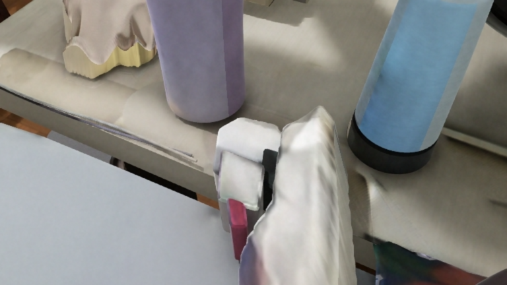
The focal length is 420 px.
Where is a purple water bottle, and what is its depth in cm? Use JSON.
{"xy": [216, 42], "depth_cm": 30.1}
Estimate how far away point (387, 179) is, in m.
0.330
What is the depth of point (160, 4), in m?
0.277
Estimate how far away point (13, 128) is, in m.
0.376
